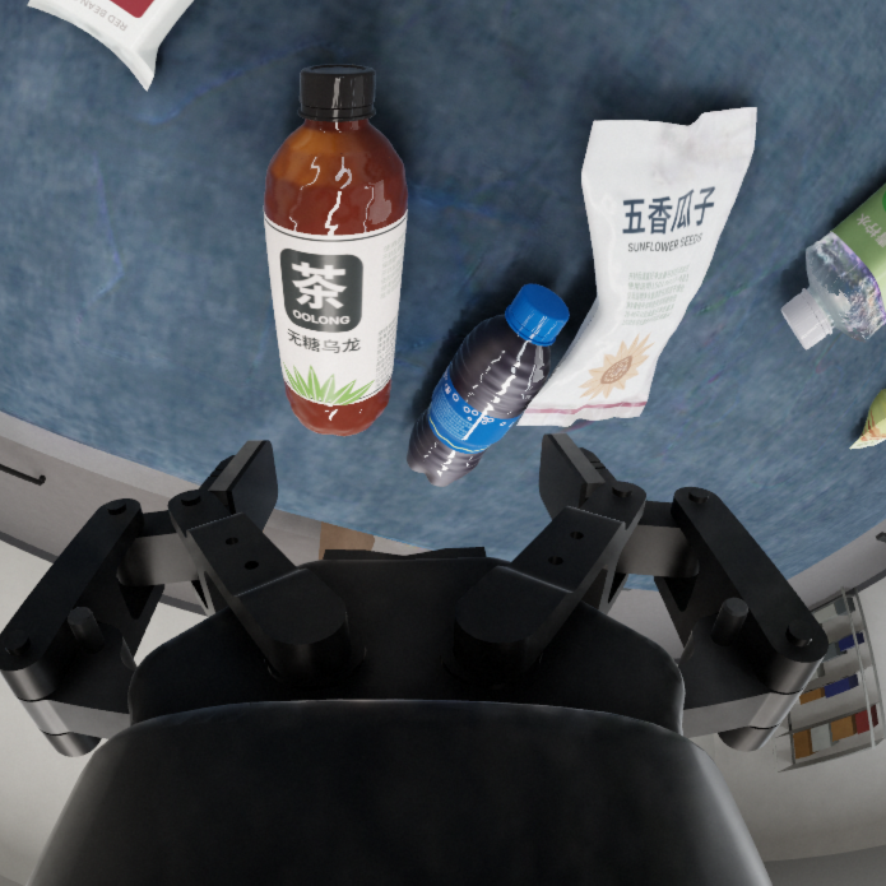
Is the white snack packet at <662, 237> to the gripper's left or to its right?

right

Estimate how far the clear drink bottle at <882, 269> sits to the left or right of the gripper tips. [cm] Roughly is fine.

right 27

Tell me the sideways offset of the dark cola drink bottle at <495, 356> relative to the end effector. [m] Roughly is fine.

right 0.05

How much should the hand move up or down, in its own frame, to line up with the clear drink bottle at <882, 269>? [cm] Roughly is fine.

up 8

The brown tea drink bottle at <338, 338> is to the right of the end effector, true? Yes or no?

No

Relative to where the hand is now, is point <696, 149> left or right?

right

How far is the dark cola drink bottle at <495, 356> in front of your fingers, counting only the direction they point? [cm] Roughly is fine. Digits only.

11

